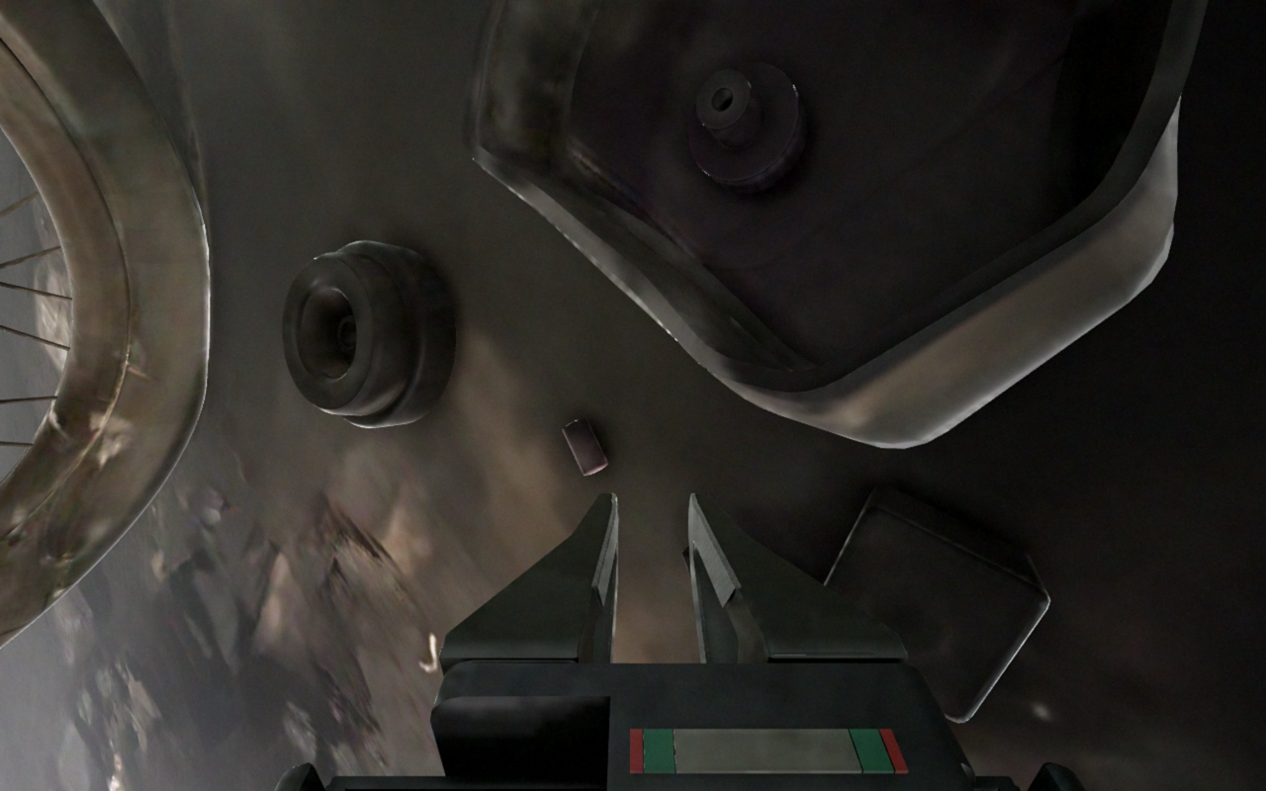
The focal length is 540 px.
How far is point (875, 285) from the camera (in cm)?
20.8
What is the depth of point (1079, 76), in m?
0.17
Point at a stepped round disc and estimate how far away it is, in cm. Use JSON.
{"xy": [729, 110], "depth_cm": 19.1}
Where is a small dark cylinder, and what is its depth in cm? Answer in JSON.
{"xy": [586, 439], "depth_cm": 27.1}
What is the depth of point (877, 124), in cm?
20.4
